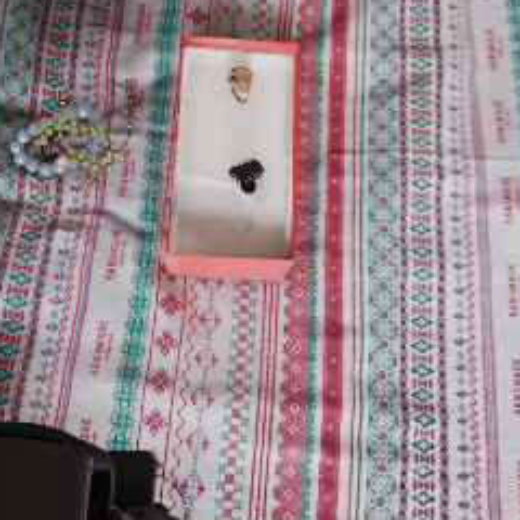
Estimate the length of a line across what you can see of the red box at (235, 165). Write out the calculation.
Real size ~ 19.3 cm
Edges: (229, 276), (242, 39)
Size in pixels = sqrt((242 - 229)**2 + (276 - 39)**2) = 237 px
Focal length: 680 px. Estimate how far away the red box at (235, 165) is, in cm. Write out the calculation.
Depth = focal length * real size / size in pixels = 680 * 19.3 / 237 = 55.4 cm
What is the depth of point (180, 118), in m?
0.533
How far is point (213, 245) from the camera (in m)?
0.514
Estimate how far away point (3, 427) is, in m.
0.251
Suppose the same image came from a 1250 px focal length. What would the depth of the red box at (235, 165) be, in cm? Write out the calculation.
Depth = focal length * real size / size in pixels = 1250 * 19.3 / 237 = 101.8 cm
